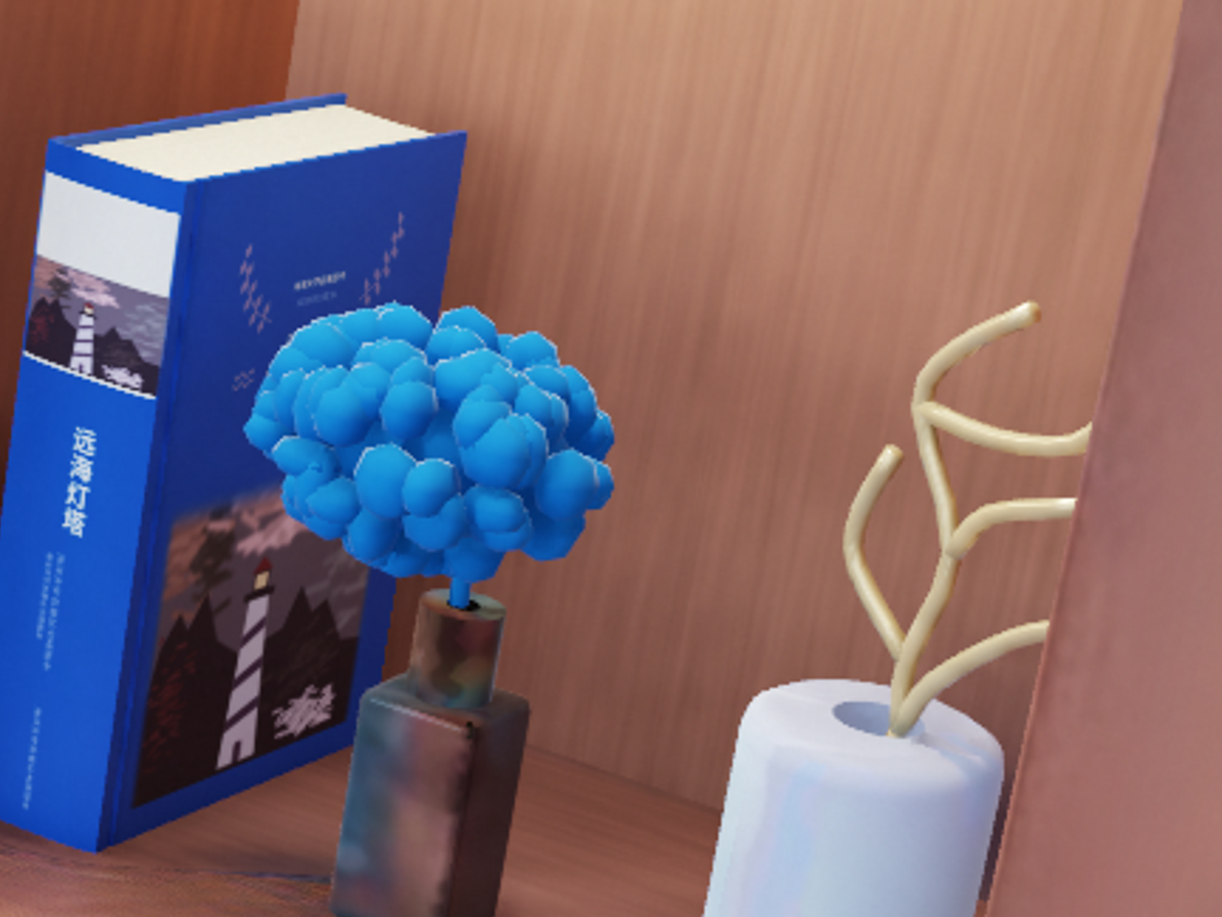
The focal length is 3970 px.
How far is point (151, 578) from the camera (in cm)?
119.2
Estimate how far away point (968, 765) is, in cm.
114.8
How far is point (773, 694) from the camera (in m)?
1.168
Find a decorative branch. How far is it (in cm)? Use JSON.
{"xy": [954, 669], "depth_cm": 113.6}
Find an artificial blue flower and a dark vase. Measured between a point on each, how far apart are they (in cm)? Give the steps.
Artificial blue flower: at (482, 471), depth ≈ 110.1 cm
Dark vase: at (442, 793), depth ≈ 117.2 cm
Gap in the image plane ≈ 9.4 cm
Depth gap = 117.2 − 110.1 = 7.1 cm
Straight-line distance = √(gap in the image plane² + depth gap²) = √(9.4² + 7.1²) = 11.8 cm
